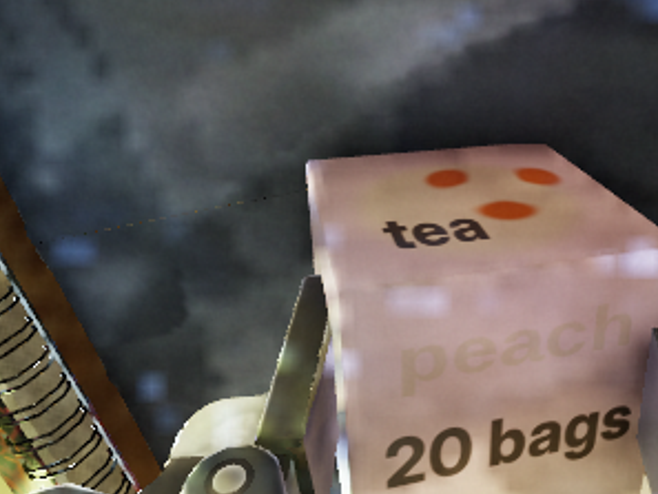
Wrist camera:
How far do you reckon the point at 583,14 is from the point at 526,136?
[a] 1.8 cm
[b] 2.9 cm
b
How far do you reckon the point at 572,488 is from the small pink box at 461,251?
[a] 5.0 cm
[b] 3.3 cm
a
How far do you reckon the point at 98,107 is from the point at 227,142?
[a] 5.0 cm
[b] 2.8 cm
b
